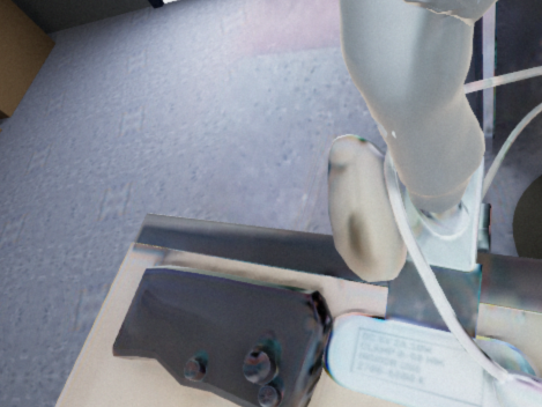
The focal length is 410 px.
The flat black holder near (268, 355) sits 165 millimetres from the camera.
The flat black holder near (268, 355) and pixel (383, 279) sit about 59 millimetres from each other.
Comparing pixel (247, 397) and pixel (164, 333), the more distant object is pixel (164, 333).
